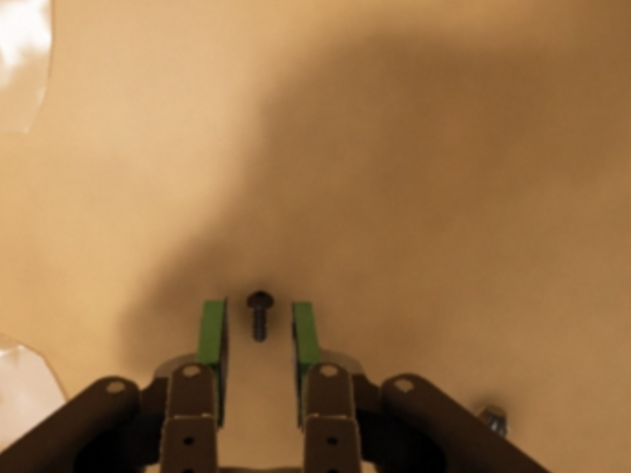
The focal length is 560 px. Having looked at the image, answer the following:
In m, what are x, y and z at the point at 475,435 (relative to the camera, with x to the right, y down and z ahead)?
(0.035, 0.048, 0.129)

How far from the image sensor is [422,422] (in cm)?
13.4

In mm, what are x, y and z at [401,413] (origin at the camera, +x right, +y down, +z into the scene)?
(20, 46, 138)

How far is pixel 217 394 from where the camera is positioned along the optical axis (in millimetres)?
154

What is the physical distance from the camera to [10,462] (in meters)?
0.11

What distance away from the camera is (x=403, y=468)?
0.477ft

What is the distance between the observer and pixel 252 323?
20.7 cm

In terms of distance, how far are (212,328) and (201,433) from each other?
0.172 feet

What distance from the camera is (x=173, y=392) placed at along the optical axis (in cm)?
13.6

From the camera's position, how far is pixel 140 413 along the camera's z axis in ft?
0.45

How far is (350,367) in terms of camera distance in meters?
0.16

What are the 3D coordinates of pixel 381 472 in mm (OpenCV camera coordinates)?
(16, 65, 148)

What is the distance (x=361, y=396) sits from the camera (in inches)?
5.80
